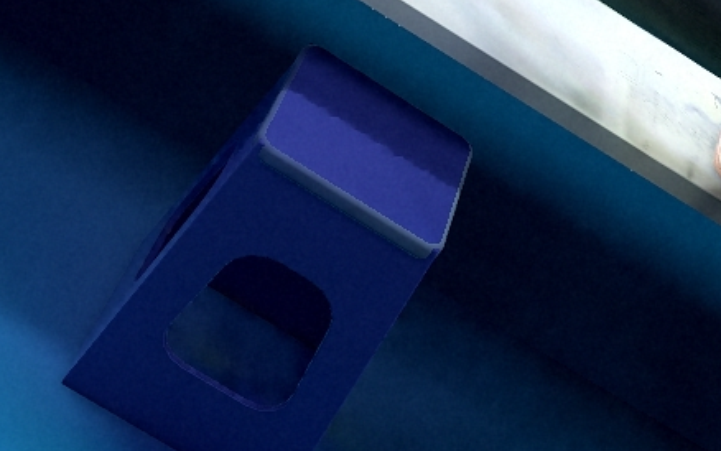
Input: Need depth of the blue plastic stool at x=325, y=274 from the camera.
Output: Around 2.31 meters.
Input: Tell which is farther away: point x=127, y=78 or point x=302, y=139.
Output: Point x=127, y=78, by depth.
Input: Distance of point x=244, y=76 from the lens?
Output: Maybe 3.26 meters.
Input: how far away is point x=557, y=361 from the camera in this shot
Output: Somewhere near 3.16 meters.
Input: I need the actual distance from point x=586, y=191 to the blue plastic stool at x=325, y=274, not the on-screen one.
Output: Close to 1.43 meters.
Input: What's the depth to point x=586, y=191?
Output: Somewhere near 3.63 meters.
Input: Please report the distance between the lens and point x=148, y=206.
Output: The depth is 2.86 meters.
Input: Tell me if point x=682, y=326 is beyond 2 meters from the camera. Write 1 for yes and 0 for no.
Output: 1
